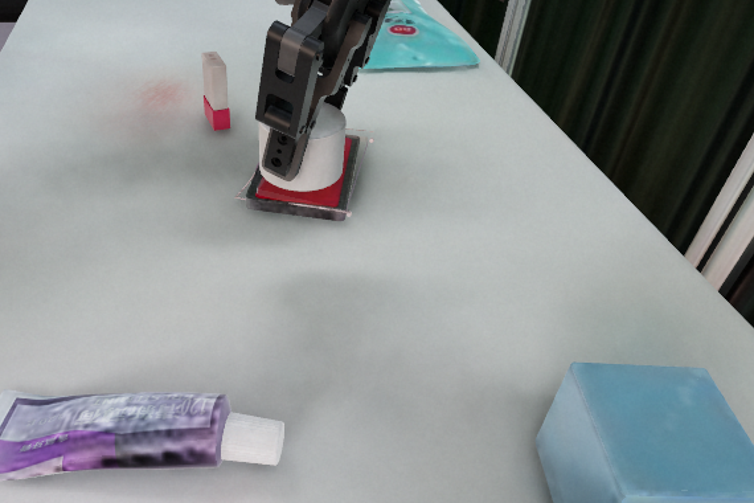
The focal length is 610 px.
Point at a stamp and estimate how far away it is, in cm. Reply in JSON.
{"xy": [220, 114], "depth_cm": 58.1}
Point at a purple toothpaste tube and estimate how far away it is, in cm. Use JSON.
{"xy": [138, 440], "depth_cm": 30.1}
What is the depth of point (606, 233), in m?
0.507
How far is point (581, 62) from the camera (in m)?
0.864
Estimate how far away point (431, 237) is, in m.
0.486
